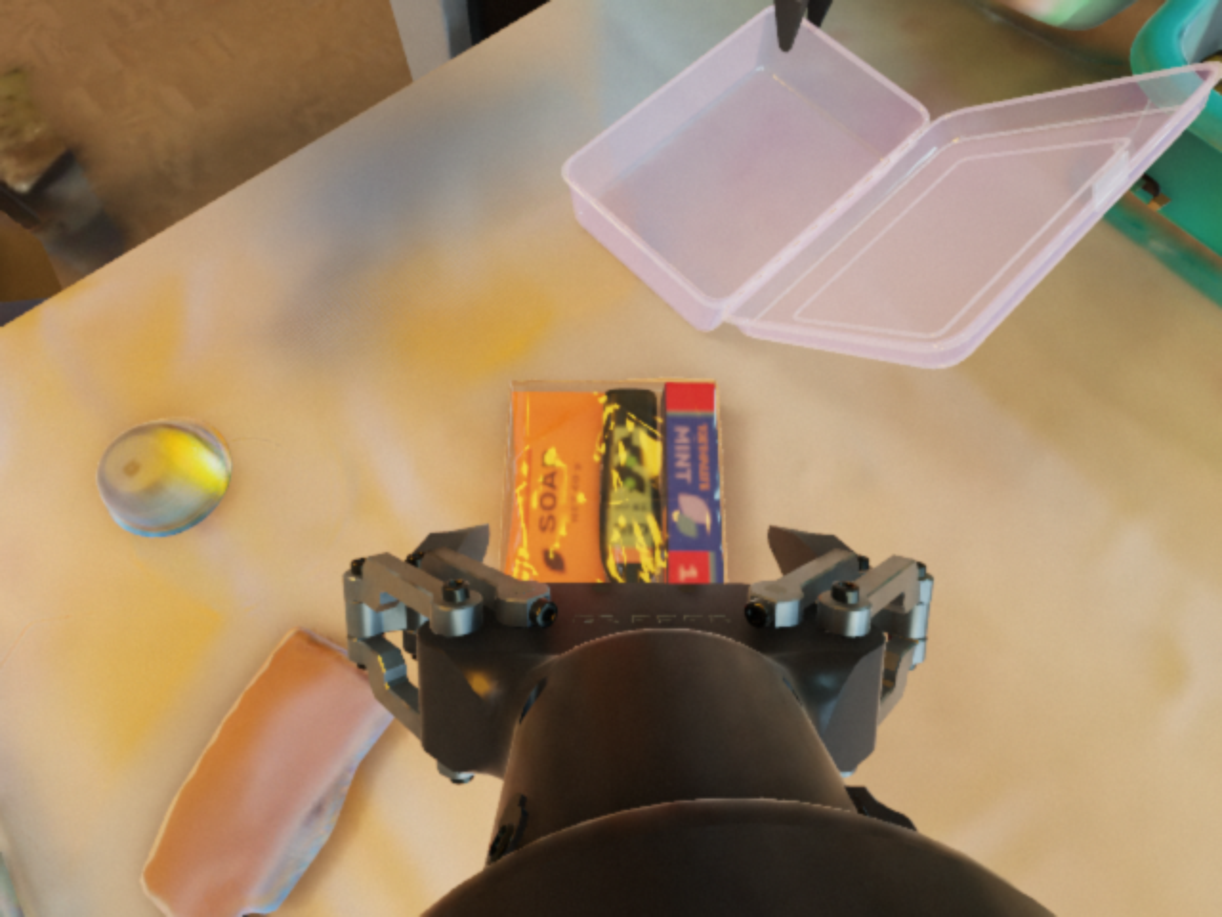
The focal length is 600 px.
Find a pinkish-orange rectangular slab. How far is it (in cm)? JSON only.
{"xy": [226, 851], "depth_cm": 22.1}
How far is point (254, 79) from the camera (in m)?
1.230
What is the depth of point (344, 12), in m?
1.291
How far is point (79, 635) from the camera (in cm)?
25.8
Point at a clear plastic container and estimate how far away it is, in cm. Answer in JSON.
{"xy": [779, 205], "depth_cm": 32.4}
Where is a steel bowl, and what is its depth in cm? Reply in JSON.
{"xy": [132, 474], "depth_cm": 25.7}
